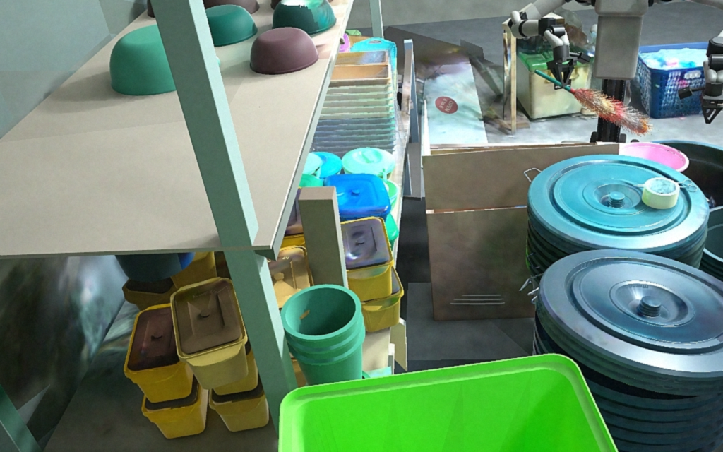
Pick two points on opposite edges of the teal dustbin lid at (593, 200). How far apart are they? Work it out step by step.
True span ≈ 50.7 cm
Edges: (527, 196), (709, 209)
Span in pixels = √((709 - 527)² + (209 - 196)²) = 182 px
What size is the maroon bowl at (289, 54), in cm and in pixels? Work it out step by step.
True span ≈ 16.4 cm
Edges: (250, 51), (317, 51)
Span in pixels = 317 - 250 = 67 px
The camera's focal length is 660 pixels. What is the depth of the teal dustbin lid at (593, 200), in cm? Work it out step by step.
Distance = focal length × true span / span in pixels = 660 × 50.7 / 182 = 183.9 cm
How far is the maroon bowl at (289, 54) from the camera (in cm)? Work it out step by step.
Distance = focal length × true span / span in pixels = 660 × 16.4 / 67 = 161.6 cm
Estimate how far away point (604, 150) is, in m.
2.203
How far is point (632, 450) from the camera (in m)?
1.505
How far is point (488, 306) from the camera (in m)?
2.616
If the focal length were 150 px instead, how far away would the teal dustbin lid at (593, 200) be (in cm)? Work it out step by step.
Distance = focal length × true span / span in pixels = 150 × 50.7 / 182 = 41.8 cm
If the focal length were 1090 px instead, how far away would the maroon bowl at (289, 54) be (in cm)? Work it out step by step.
Distance = focal length × true span / span in pixels = 1090 × 16.4 / 67 = 266.8 cm
